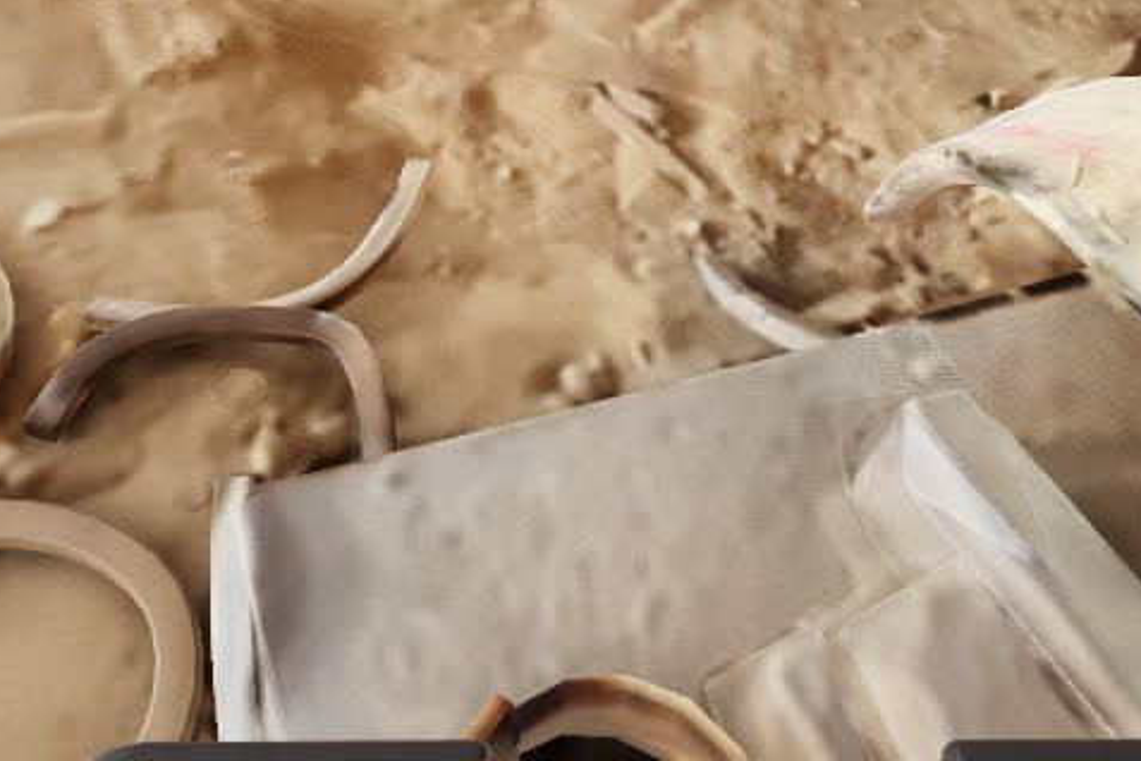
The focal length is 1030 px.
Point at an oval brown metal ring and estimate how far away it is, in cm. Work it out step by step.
Pixel: (541, 721)
Endpoints: (476, 717), (710, 717)
Apparent size = 710 − 476 = 234 px
Physical size ≈ 3.7 cm
Depth = focal length × physical size ÷ apparent size = 1030 × 3.7 ÷ 234 = 16.3 cm
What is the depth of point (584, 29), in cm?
44.1
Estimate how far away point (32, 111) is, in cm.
34.0
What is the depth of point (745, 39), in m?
0.453
